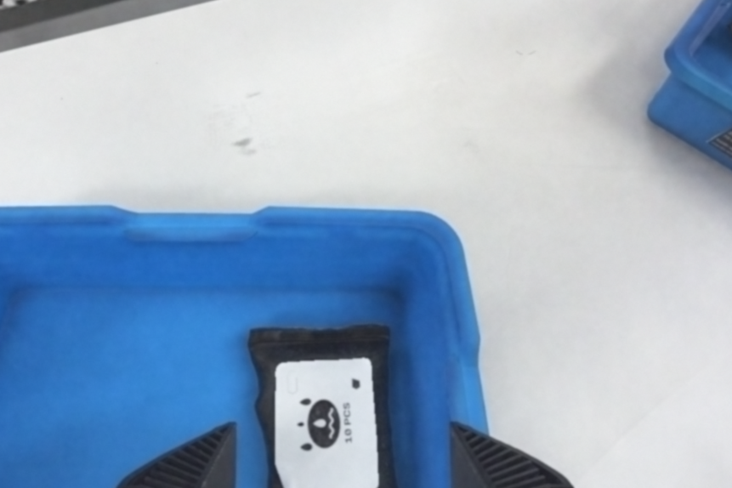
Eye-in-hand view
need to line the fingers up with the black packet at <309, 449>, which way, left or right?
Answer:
Left
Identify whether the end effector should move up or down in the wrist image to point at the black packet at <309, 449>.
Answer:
Down
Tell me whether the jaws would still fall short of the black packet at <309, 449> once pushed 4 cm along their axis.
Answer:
Yes
